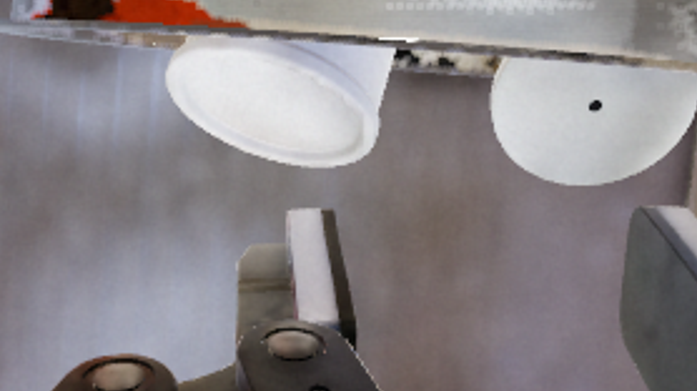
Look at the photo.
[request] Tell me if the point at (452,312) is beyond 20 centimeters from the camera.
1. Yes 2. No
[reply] 1. Yes
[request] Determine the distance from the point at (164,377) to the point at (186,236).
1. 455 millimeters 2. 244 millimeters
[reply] 2. 244 millimeters
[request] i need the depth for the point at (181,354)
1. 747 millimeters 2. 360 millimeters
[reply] 2. 360 millimeters
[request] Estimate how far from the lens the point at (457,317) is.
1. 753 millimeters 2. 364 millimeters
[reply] 2. 364 millimeters
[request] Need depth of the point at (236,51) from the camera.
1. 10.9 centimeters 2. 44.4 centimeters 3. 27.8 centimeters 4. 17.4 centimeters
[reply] 4. 17.4 centimeters
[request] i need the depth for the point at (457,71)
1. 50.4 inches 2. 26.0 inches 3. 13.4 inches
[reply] 3. 13.4 inches
